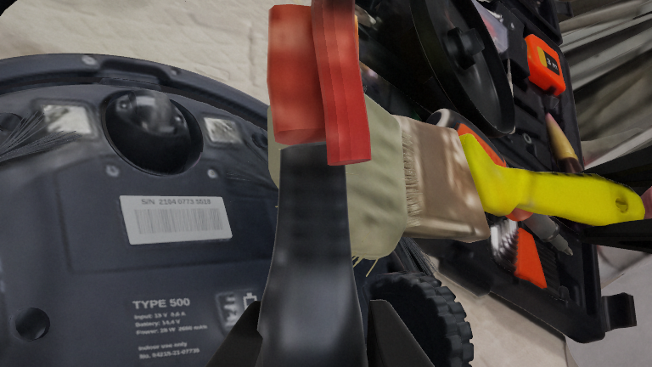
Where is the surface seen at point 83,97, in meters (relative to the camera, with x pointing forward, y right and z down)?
(0.296, -0.109, -0.039)

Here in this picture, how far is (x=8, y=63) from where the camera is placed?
0.29 meters

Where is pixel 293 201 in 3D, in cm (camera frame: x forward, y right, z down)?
(9.4, -0.5, 0.3)

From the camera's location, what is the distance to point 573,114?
2.335ft

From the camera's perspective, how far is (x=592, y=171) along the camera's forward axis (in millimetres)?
284

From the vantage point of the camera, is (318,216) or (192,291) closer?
(318,216)

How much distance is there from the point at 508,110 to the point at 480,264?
6.56 inches

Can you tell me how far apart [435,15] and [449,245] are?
0.19 metres

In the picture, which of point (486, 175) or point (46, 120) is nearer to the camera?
point (486, 175)

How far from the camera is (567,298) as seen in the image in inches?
20.88

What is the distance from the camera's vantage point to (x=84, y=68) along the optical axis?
31.1 cm

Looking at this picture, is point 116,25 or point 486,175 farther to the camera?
point 116,25

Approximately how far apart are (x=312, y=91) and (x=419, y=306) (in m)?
0.24

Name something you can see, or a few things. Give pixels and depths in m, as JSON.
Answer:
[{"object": "black cable", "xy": [326, 304], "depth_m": 0.093}]

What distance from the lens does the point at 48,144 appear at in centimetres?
26.9

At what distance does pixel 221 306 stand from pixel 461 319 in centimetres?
11.7

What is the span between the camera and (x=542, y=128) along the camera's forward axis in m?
0.66

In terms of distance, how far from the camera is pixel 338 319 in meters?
0.09
